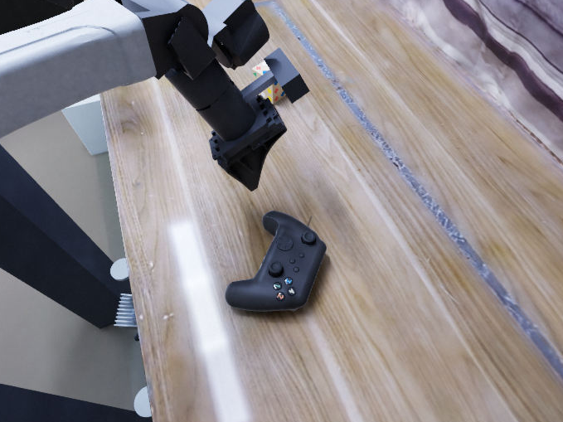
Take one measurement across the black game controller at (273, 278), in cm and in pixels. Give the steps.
Real span ≈ 13.6 cm
Edges: (258, 310), (302, 223)
Apparent span = sqrt((302 - 258)^2 + (310 - 223)^2) = 97 px
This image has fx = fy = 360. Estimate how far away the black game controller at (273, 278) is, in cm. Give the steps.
Distance = focal length * real span / apparent span = 360 * 13.6 / 97 = 50.5 cm
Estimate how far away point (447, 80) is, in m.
0.755
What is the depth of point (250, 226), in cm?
55.6
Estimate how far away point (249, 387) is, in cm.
43.1
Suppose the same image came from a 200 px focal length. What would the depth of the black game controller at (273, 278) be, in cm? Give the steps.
Distance = focal length * real span / apparent span = 200 * 13.6 / 97 = 28.0 cm
